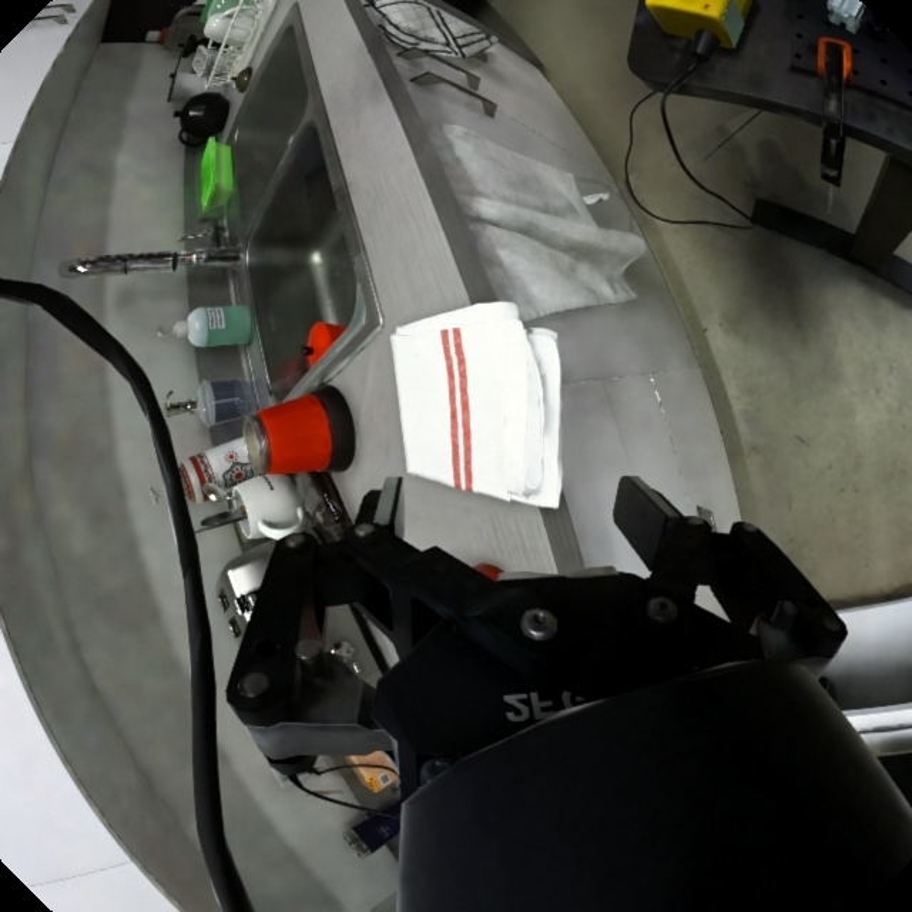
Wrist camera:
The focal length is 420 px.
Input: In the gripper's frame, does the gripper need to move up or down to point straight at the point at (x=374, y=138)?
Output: Up.
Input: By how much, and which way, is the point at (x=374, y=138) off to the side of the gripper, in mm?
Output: Left 98 mm.
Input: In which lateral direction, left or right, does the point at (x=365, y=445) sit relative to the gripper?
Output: Left.
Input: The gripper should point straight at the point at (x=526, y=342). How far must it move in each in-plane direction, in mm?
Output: Right 38 mm, then up 42 mm.
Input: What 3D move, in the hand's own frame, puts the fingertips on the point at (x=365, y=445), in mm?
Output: Left 115 mm, then down 95 mm, then forward 317 mm.
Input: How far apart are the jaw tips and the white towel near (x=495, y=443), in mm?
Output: 167 mm.
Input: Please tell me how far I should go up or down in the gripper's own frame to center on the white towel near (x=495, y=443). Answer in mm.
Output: Down 40 mm.
